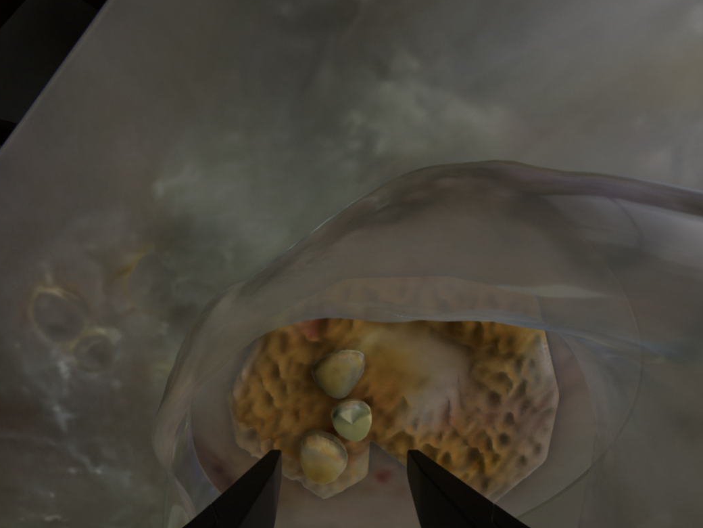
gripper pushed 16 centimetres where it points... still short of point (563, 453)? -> No.
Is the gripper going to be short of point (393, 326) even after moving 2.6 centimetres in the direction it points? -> Yes.
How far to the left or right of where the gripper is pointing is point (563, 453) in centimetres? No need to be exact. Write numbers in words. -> Fourteen centimetres to the right.
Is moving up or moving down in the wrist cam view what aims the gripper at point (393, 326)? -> Up.
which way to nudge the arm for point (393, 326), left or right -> Right.
